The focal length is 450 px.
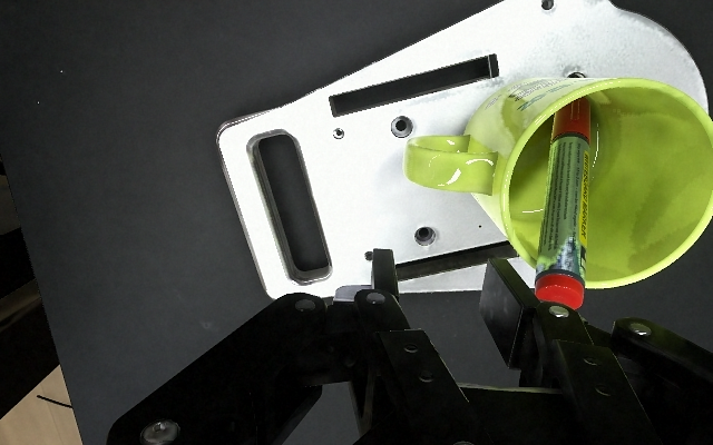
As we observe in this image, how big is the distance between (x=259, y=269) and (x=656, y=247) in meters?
0.220

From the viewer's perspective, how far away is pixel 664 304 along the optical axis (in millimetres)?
320

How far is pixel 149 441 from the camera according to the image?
69 millimetres

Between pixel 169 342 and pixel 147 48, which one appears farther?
pixel 169 342

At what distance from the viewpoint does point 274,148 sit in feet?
0.964

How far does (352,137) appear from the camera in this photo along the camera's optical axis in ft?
0.886

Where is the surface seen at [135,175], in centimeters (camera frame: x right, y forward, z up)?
(-14.7, 30.2, 3.1)

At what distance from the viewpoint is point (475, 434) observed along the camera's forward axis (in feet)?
0.229

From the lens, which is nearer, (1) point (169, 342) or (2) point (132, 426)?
(2) point (132, 426)

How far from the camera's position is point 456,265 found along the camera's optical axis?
0.299 m

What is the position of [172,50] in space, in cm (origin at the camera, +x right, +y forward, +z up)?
(-11.2, 27.7, 10.5)

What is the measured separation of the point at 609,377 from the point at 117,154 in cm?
30.4

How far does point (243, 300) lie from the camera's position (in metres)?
0.329

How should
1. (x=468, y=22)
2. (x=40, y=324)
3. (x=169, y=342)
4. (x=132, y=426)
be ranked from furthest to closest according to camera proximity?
(x=40, y=324)
(x=169, y=342)
(x=468, y=22)
(x=132, y=426)

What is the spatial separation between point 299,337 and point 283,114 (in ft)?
0.620

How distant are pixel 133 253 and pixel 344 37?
206mm

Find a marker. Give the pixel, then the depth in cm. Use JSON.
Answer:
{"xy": [568, 253], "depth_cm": 17.3}

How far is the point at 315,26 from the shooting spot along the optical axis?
0.270 m
